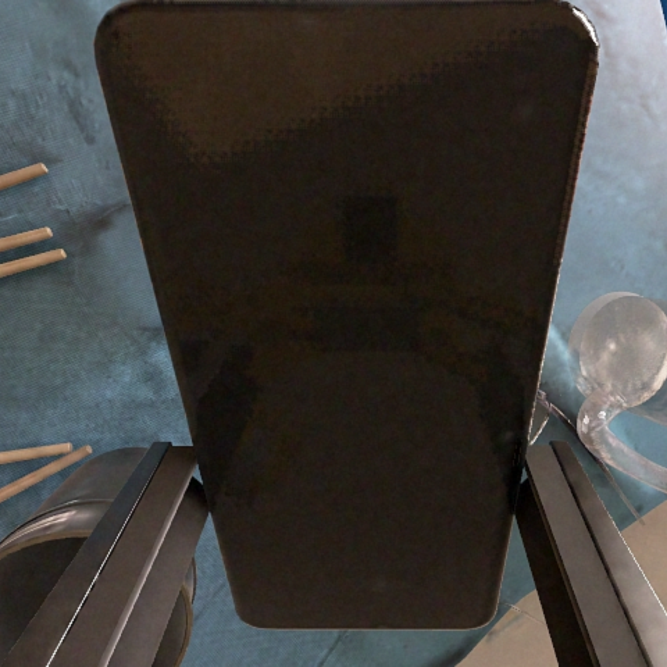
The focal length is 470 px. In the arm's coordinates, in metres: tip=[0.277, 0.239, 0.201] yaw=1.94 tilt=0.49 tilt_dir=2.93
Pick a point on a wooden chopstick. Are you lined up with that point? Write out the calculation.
Wooden chopstick: pixel (3, 181)
Going straight down, the gripper lands at: (301, 352)
Offset right in the image ≈ -0.140 m
Offset up in the image ≈ 0.091 m
Image right, in the arm's axes = (cos(yaw), sin(yaw)) = (cos(1.94), sin(1.94)) = (-0.361, 0.933)
Image up, in the arm's axes = (-sin(yaw), cos(yaw)) = (-0.933, -0.361)
Move = offset right × image right + offset up × image up = -0.140 × (-0.361, 0.933) + 0.091 × (-0.933, -0.361) = (-0.034, -0.163) m
New position = tip + move = (0.277, 0.239) + (-0.034, -0.163) = (0.243, 0.076) m
Length of the move = √((-0.034)² + (-0.163)²) = 0.167 m
Lined up (within 0.02 m)? 0.167 ≥ 0.02, so no
